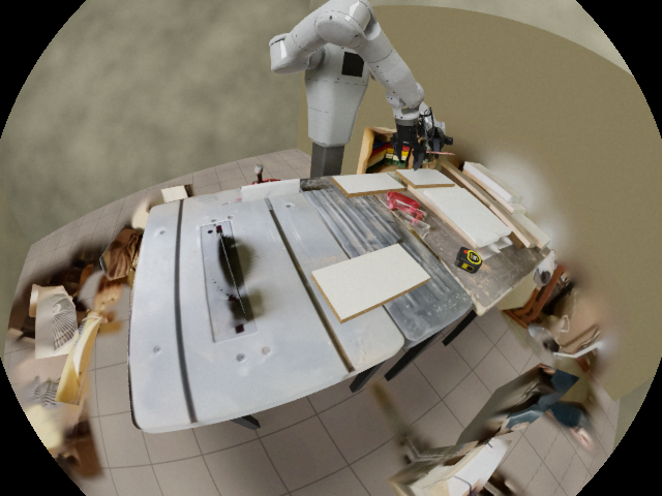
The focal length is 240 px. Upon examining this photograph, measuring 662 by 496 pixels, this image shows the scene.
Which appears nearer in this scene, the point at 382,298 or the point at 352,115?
the point at 382,298

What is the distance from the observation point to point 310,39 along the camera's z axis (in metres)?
0.410

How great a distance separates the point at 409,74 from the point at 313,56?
30.6 cm

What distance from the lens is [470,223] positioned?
651 mm

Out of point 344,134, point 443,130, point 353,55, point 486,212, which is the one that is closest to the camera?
point 353,55

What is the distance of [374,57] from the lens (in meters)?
0.420

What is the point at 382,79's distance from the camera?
0.492 metres

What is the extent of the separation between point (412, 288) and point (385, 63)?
1.721ft

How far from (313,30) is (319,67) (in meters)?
0.264

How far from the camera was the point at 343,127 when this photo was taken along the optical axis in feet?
2.644

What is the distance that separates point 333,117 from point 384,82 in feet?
0.927

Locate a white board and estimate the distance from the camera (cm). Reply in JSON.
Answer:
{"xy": [374, 287], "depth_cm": 46.7}

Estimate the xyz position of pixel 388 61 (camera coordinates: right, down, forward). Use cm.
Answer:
(13.5, -43.8, 43.3)

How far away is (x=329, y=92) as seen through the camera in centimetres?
67.4

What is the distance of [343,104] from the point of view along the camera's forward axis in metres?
0.733

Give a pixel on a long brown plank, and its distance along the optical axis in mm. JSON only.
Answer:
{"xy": [519, 234], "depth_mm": 661}

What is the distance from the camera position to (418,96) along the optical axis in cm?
55.4

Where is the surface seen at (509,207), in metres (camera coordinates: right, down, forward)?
(0.714, -0.163, 0.767)
